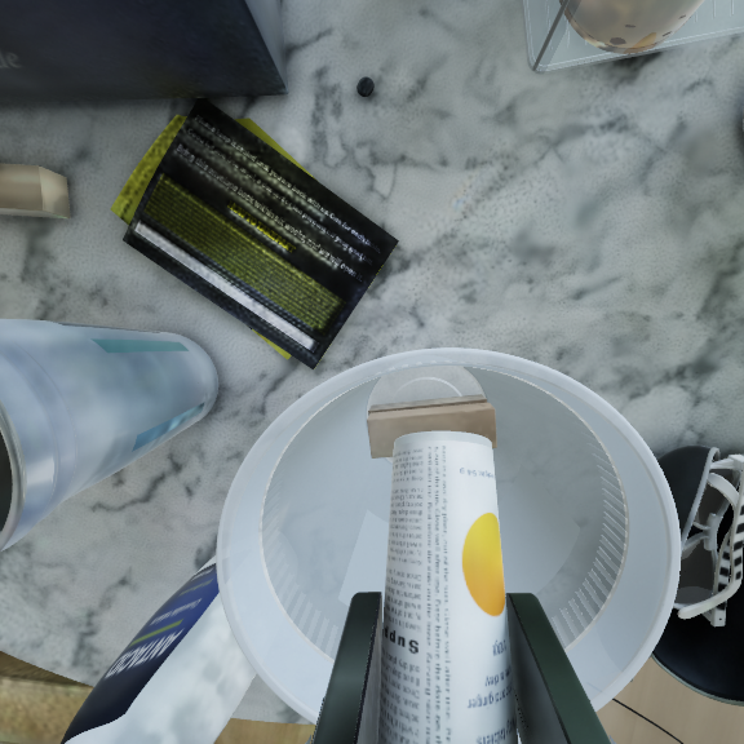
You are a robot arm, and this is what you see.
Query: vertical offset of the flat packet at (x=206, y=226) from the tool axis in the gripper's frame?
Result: Up 0.145 meters
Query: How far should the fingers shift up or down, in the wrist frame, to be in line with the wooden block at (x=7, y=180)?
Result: Up 0.166 meters
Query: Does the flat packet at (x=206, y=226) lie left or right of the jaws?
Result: Left
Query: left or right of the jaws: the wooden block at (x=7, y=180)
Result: Left
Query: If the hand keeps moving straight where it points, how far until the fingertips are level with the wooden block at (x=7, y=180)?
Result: 0.114 meters
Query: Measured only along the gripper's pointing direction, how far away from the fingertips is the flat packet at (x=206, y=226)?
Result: 0.125 meters
